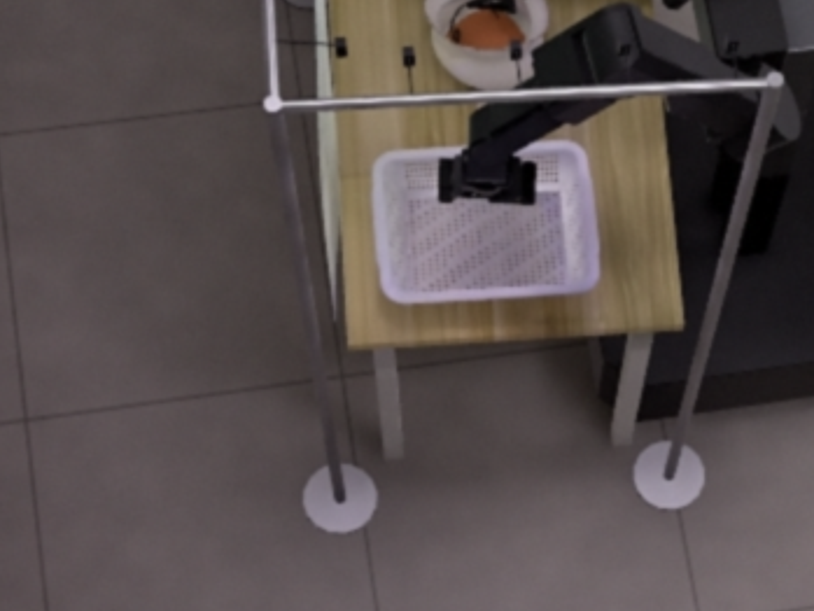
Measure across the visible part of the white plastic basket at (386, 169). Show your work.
Real span ≈ 35.9 cm
Edge pixels: (373, 229), (596, 215)
Span in the image = √((596 − 373)² + (229 − 215)²) = 223 px
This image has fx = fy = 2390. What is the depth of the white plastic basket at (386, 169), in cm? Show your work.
Depth = focal length × real span ÷ span in the image = 2390 × 35.9 ÷ 223 = 384.8 cm
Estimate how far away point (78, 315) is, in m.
4.620
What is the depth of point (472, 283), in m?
3.934
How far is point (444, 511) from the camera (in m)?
4.581
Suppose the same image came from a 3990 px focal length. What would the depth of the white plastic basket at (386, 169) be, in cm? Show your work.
Depth = focal length × real span ÷ span in the image = 3990 × 35.9 ÷ 223 = 642.3 cm
